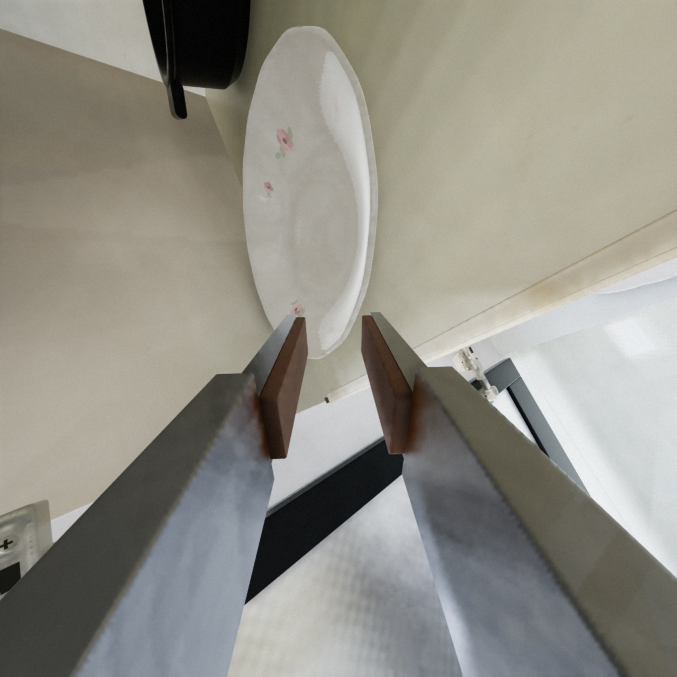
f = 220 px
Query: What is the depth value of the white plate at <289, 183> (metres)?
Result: 0.190
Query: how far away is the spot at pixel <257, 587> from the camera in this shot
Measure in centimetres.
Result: 15.3
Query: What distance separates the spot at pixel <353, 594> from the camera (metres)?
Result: 0.181
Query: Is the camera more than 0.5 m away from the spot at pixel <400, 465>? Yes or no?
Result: No.
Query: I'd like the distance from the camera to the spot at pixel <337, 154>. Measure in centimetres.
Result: 13.8
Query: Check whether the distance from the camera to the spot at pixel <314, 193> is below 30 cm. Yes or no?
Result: Yes.
